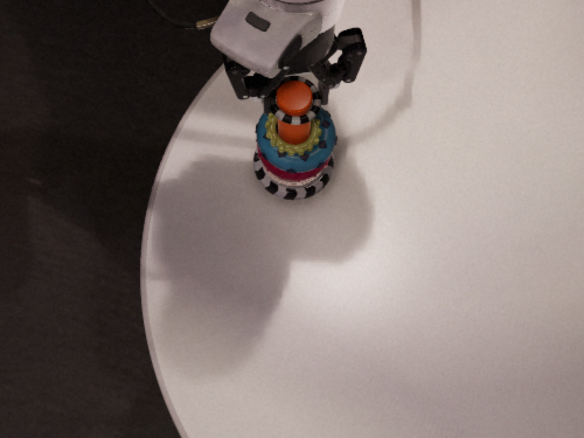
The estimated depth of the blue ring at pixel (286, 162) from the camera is 0.898 m.
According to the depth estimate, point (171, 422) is 1.932 m from the camera.
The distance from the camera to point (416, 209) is 0.993 m.
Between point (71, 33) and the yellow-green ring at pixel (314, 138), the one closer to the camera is the yellow-green ring at pixel (314, 138).
